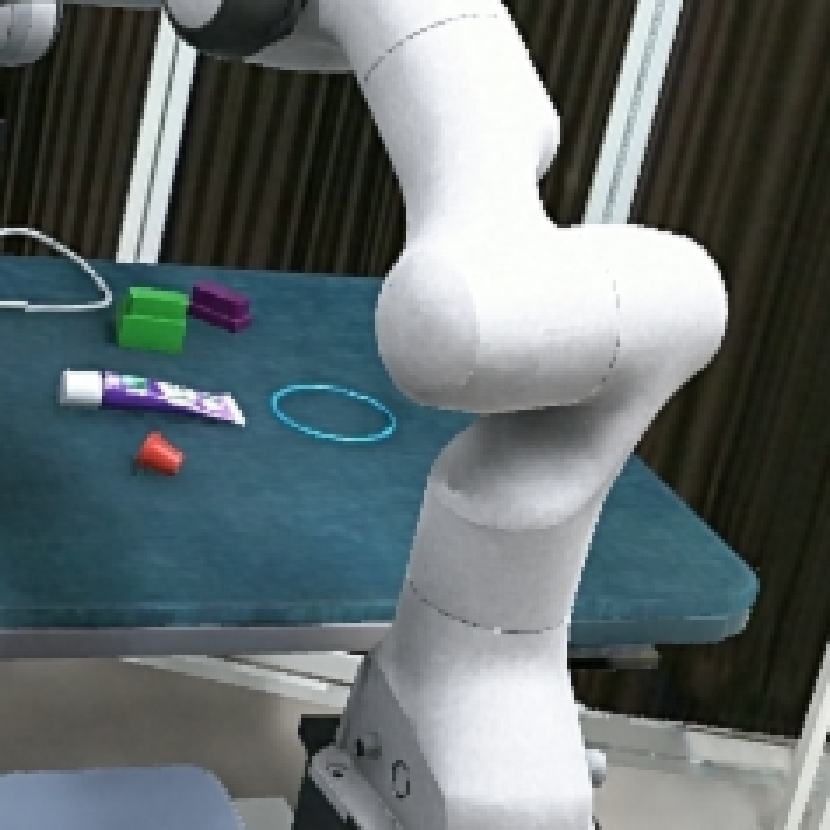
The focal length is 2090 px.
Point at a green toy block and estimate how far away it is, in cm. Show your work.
Location: (138, 316)
Opposite edges: (116, 315), (184, 323)
Apparent span = √((184 − 116)² + (323 − 315)²) = 68 px
Actual span ≈ 6.5 cm
Depth = focal length × actual span / apparent span = 2090 × 6.5 / 68 = 199.8 cm
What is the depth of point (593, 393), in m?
1.291
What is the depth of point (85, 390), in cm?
182.6
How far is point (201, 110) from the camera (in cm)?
254.6
